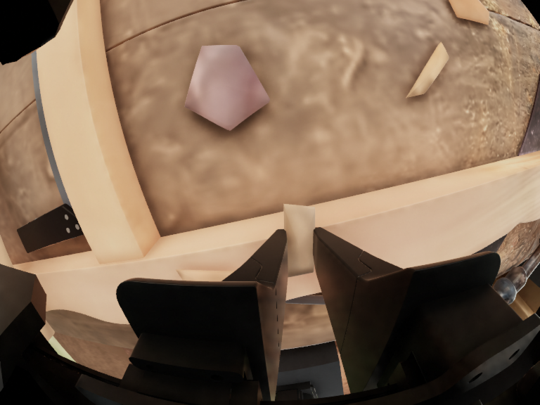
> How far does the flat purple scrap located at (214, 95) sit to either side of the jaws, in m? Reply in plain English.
The arm's lateral step to align the jaws with the flat purple scrap located at (214, 95) is 0.045 metres left.
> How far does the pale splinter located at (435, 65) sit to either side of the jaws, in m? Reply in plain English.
The arm's lateral step to align the jaws with the pale splinter located at (435, 65) is 0.098 metres right.
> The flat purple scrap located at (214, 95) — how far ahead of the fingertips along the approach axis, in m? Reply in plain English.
Along where the gripper points, the separation between its tips and the flat purple scrap located at (214, 95) is 0.038 metres.
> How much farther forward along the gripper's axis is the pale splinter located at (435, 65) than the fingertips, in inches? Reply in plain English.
For the fingertips to be even with the pale splinter located at (435, 65), the arm must advance 1.7 inches.
